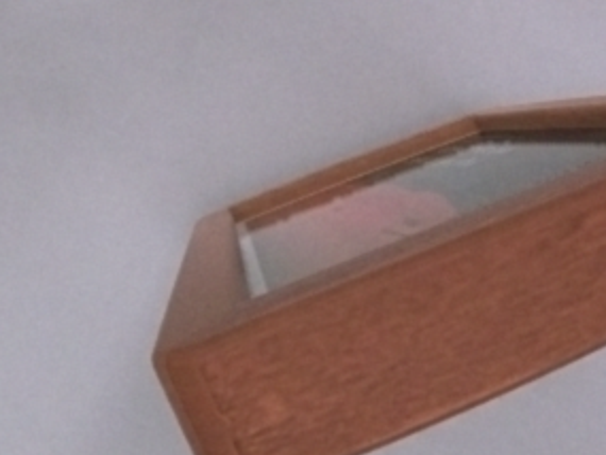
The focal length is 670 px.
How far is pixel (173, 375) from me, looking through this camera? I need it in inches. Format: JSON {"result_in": 3.1}
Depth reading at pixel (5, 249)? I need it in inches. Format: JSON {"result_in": 10.1}
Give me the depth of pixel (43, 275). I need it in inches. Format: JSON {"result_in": 9.9}
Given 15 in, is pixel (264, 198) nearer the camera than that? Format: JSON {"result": true}
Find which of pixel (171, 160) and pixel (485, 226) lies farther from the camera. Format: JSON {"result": "pixel (171, 160)"}
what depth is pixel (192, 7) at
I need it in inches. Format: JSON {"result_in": 11.3}
